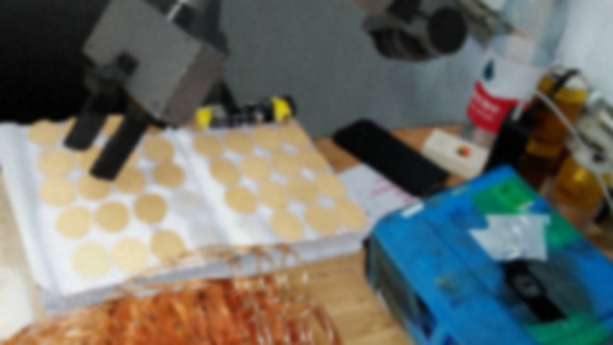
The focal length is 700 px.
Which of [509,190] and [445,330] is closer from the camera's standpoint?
[445,330]

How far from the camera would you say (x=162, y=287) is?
702mm

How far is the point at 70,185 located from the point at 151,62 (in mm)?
191

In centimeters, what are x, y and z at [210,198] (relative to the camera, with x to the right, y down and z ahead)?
(-11.2, 3.0, 82.1)

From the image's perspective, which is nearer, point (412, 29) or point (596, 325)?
point (596, 325)

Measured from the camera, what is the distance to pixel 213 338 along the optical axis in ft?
2.12

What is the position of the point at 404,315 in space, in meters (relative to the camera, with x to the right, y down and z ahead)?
(0.106, 0.154, 0.753)

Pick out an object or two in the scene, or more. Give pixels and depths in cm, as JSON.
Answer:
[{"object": "blue machine", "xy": [466, 300], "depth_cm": 69.2}]

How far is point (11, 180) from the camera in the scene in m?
0.76

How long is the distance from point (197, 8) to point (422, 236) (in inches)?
12.99

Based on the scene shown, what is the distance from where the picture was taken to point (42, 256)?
27.07 inches

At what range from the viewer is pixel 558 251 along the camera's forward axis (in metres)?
0.73

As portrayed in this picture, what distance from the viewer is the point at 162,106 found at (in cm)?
67.0

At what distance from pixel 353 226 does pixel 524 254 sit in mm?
193

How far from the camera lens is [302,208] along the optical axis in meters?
0.83

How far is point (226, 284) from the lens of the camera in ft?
2.32

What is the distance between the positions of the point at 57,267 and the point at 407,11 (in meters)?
0.47
